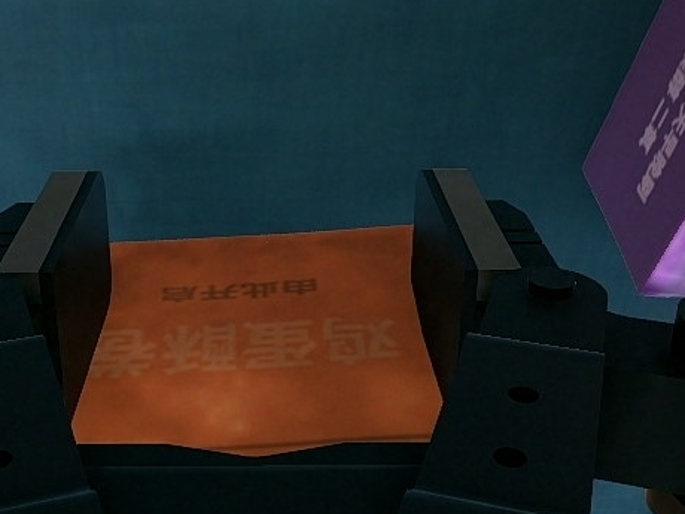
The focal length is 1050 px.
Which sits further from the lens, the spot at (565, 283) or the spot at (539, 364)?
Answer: The spot at (565, 283).
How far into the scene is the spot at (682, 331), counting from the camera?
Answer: 11.1 cm.
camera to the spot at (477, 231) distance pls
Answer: 13.2 cm.
